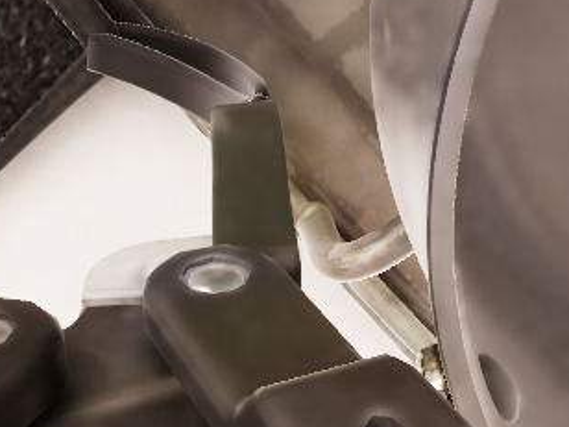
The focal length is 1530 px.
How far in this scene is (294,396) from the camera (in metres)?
0.099

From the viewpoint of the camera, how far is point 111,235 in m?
0.304

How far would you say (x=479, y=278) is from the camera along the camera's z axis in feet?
0.817

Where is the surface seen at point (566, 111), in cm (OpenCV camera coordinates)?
(4.6, -1.7, 25.2)

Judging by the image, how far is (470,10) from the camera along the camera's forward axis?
15.7cm

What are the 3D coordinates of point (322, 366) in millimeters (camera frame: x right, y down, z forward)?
(3, 11, 109)

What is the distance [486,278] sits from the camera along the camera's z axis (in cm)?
25.1

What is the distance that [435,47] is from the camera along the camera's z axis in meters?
0.172

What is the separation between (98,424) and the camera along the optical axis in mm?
117

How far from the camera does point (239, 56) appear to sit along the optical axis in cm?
29.3

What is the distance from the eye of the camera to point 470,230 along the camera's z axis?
25.1cm

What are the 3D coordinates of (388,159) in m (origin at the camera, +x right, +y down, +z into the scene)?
(0.015, -0.007, 0.216)
